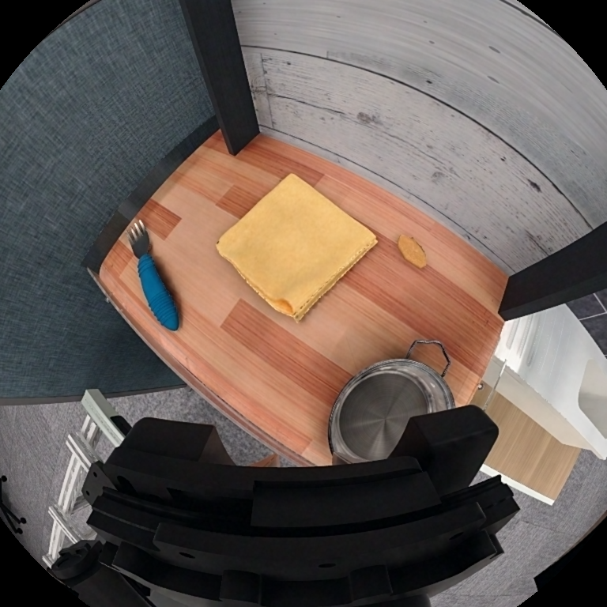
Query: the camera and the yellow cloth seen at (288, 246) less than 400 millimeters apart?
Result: yes
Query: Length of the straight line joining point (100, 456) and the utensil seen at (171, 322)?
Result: approximately 1121 millimeters
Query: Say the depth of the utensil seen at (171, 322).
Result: approximately 203 millimeters
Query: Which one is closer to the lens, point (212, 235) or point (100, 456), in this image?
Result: point (212, 235)
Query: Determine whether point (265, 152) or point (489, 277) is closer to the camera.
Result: point (489, 277)
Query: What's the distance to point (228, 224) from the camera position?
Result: approximately 231 millimeters
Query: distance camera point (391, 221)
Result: approximately 224 millimeters
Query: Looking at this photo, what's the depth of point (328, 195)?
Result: approximately 233 millimeters
